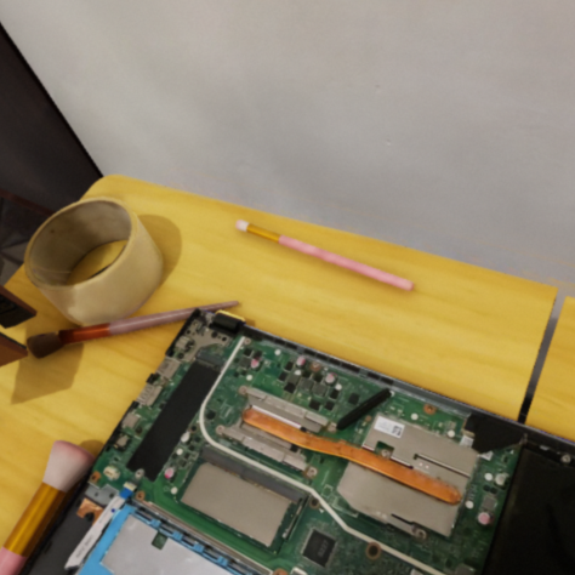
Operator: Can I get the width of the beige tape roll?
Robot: approximately 102 mm
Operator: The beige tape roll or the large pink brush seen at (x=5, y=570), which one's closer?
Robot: the large pink brush
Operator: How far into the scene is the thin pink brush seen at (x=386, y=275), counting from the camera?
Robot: approximately 406 mm
